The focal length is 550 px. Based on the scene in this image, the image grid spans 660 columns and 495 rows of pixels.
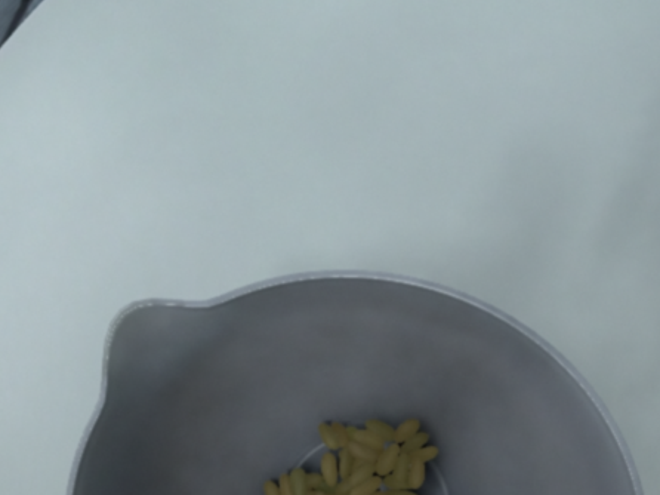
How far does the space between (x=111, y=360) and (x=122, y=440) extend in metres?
0.036

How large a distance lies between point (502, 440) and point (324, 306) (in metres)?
0.116

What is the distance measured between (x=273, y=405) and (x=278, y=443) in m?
0.029

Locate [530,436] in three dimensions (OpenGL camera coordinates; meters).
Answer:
(0.088, -0.086, -0.224)

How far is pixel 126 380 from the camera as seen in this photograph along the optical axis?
190 mm

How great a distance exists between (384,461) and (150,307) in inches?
6.17

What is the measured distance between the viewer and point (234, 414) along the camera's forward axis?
0.853 feet

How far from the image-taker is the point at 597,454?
17.0cm

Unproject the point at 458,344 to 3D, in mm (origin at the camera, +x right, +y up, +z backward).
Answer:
(52, -40, -218)

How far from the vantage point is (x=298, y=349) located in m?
0.249

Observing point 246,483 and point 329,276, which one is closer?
point 329,276

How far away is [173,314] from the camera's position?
0.191 m

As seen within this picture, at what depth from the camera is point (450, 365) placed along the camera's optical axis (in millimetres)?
241

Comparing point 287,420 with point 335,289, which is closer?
point 335,289

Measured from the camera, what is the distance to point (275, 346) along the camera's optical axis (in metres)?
0.241

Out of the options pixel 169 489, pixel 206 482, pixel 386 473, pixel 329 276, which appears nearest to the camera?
pixel 329 276

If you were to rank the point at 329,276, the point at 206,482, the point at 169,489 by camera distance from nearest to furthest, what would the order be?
the point at 329,276, the point at 169,489, the point at 206,482

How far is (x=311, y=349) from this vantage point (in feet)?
0.826

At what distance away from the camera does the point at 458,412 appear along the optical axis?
259 millimetres

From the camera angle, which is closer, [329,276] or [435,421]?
[329,276]

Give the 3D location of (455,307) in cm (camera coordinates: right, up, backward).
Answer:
(4.3, -2.1, -18.5)

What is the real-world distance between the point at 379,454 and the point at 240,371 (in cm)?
9.4

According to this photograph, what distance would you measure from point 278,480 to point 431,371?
111 millimetres
